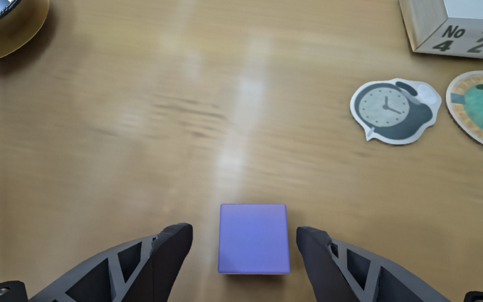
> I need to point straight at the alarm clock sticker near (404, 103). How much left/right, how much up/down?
Right 0.11 meters; up 0.06 meters
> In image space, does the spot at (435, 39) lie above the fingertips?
Yes
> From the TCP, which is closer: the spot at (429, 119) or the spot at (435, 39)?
The spot at (429, 119)
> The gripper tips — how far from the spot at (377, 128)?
About 0.11 meters
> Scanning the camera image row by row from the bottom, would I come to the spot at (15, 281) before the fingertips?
Yes
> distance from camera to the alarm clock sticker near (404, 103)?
About 0.18 meters
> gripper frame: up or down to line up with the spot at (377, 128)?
Up
